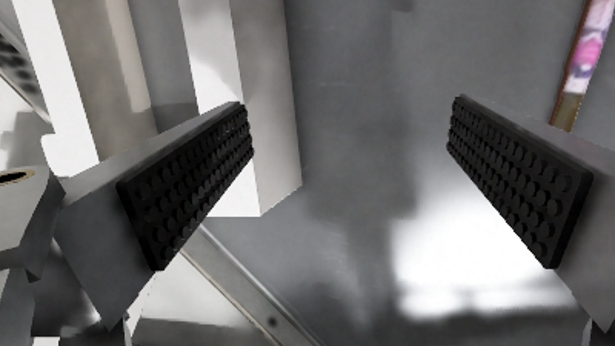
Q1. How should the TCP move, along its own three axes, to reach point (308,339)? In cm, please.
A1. left: 3.5 cm, down: 21.8 cm, forward: 6.9 cm

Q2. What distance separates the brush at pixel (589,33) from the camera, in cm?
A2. 18.3 cm

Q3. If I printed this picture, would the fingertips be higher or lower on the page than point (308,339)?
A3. higher

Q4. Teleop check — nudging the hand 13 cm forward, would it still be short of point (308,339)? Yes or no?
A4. no

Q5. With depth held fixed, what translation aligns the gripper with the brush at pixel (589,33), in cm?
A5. right: 13.8 cm, up: 3.1 cm

